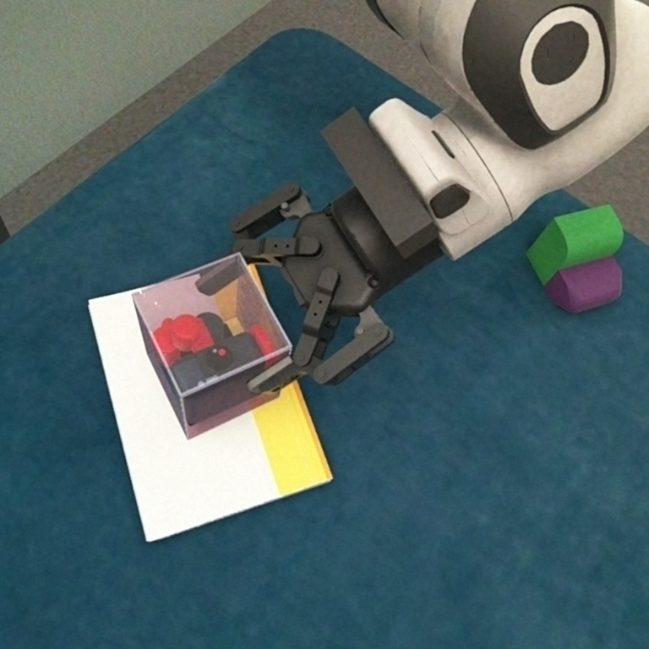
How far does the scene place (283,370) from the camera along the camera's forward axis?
45.8 centimetres

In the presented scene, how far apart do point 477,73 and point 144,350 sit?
0.351m

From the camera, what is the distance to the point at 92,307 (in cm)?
57.3

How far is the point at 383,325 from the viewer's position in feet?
1.433

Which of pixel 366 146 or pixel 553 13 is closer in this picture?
pixel 553 13

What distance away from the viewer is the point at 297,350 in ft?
1.484

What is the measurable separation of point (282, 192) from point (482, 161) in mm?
146

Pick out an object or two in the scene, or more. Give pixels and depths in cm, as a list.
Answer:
- clear box (228, 340): 44.2 cm
- purple toy brick (578, 292): 62.8 cm

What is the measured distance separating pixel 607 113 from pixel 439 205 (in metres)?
0.117

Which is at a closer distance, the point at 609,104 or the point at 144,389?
the point at 609,104

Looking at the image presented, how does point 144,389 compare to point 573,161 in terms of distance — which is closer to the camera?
point 573,161

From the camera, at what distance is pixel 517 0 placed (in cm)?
32.4

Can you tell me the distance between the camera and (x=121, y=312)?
575mm

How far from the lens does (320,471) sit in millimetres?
535

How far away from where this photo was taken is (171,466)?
20.56 inches

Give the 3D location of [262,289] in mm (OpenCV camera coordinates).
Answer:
(-56, -32, 601)

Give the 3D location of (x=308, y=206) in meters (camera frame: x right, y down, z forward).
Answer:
(-0.011, -0.085, 0.479)

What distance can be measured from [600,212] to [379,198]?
0.341 m
